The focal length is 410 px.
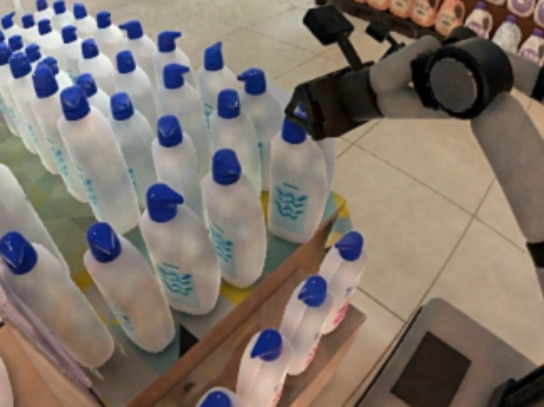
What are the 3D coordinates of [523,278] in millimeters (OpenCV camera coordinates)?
(957, 253, 1318)

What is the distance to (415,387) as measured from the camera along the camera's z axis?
33.58 inches

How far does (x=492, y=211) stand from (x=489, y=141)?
1.44m

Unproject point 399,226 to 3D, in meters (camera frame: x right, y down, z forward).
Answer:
(0.472, 0.079, 1.453)

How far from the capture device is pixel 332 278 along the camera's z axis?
2.037 feet

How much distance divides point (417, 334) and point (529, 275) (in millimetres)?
722

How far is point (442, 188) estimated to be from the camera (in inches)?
63.27

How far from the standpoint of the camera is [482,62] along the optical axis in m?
0.28

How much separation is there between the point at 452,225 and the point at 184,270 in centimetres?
126.6

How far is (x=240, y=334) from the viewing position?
732mm

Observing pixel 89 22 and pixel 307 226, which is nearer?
pixel 307 226

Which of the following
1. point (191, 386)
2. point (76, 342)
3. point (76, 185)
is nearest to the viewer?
point (76, 342)

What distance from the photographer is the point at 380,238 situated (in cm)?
141.2

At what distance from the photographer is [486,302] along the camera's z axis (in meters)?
1.25

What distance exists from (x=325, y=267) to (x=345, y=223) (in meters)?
0.20

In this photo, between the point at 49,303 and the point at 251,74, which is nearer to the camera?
the point at 49,303

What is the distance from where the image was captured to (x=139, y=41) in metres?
0.82
